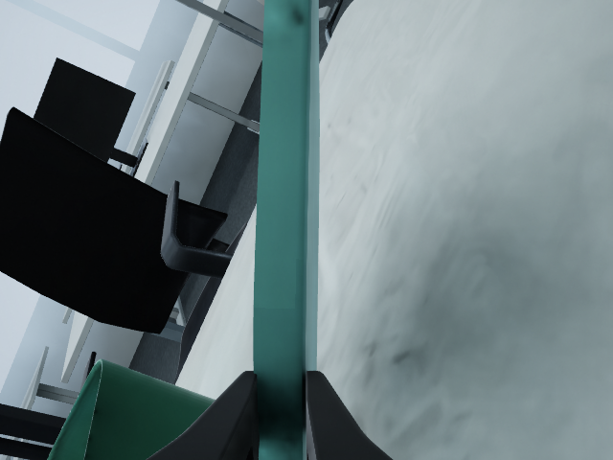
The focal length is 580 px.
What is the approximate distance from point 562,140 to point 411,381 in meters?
0.15

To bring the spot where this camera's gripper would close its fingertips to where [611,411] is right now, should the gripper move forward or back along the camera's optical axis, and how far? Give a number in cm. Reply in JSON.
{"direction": "forward", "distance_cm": 9.3}

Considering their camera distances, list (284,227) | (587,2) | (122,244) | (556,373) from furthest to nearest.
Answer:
(122,244) → (587,2) → (556,373) → (284,227)

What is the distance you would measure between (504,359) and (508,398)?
18 mm

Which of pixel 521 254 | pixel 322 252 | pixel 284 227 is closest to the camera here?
pixel 284 227

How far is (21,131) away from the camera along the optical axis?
129.4cm

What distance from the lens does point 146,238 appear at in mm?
1425

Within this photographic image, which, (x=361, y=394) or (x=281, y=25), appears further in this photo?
(x=361, y=394)

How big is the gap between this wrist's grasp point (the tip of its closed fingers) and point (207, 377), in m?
0.55

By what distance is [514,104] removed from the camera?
327mm

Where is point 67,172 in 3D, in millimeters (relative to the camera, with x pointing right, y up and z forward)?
(-554, 132, 1337)

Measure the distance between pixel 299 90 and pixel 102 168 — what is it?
4.160ft

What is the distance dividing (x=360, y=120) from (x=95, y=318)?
1.21 meters

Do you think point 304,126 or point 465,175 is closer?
point 304,126

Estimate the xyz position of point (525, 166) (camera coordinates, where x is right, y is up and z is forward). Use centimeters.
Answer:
(11.4, 3.3, 30.1)

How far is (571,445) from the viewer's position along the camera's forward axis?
221mm

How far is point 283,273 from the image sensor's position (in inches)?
4.36

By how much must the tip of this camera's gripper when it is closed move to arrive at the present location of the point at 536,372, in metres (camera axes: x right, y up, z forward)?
(0.104, -0.027, 0.129)

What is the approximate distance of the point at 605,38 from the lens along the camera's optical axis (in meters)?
0.28

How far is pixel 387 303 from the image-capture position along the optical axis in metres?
0.37

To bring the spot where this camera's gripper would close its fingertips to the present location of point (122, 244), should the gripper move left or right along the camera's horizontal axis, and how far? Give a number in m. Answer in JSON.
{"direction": "left", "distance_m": 0.455}

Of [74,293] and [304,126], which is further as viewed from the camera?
[74,293]

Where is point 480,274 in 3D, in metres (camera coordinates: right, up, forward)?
(0.091, -0.023, 0.301)

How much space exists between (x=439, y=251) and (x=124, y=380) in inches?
8.13

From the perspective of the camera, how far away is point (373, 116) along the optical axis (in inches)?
19.47

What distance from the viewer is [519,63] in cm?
33.7

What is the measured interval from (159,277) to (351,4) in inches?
40.79
